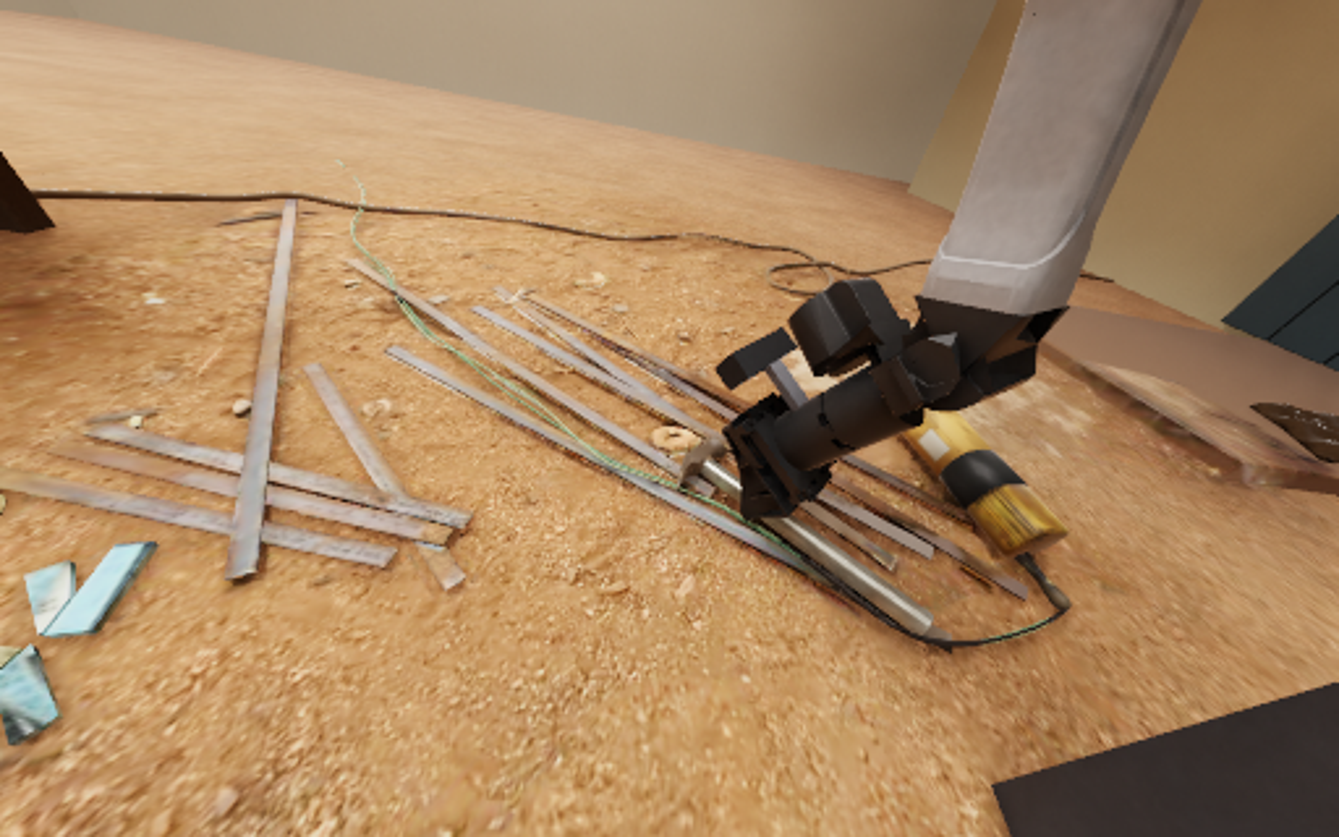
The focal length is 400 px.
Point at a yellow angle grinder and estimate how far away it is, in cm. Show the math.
Pixel: (1023, 513)
Edges: (978, 525), (1024, 482)
Size in pixels = √((1024 − 978)² + (525 − 482)²) = 63 px
True size ≈ 7.1 cm
Depth = focal length × true size ÷ size in pixels = 400 × 7.1 ÷ 63 = 45.1 cm
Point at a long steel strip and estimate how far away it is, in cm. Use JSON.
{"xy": [704, 516], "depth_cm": 42.8}
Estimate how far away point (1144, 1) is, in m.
0.158
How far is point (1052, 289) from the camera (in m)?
0.209
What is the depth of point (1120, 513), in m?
0.553
